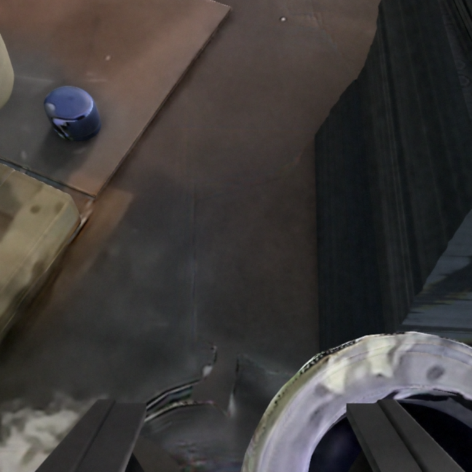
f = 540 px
[request] quick check: the surface at [345, 234] left or right of the tool tip
Tell me briefly.
[reply] Going by the photo, right.
[request] If I want the fingers aimed exactly at the surface at [150, 200], how do I shift them without going forward? Answer in a sentence.
[reply] Slide 6.1 centimeters left and 5.3 centimeters up.
[request] how far is the surface at [366, 318] off the gripper centerline, left or right? Tell me briefly.
[reply] 6.4 centimeters right, more or less.
[request] What's the z-distance of the surface at [345, 234] from the camera? Answer in a sentence.
[reply] It's roughly 31.2 centimeters from the lens.
